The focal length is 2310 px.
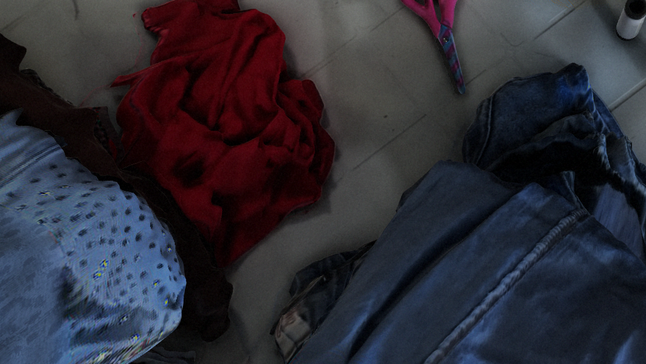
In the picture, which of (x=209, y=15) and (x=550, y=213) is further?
(x=209, y=15)

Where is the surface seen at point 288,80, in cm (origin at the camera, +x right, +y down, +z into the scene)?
(-3.0, -8.7, 198.2)

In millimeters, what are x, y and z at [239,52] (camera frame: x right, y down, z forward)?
(-71, -111, 1972)

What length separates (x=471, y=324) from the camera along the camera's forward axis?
1.807 metres

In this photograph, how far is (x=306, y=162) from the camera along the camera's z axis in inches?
76.81

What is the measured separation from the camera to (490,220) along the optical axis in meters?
1.840

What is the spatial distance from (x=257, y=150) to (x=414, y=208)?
149 mm

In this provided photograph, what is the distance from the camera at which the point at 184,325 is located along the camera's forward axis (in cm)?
190.2

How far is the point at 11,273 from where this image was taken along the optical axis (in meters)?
1.795

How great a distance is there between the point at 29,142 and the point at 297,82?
253mm

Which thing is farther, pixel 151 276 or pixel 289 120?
pixel 289 120

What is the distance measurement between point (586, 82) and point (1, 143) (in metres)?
0.503

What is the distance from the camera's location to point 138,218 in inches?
71.90

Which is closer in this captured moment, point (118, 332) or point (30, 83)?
point (118, 332)

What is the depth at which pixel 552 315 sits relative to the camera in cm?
181.1

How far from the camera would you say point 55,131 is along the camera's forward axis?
189.1 centimetres

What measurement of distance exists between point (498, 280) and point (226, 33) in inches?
13.48
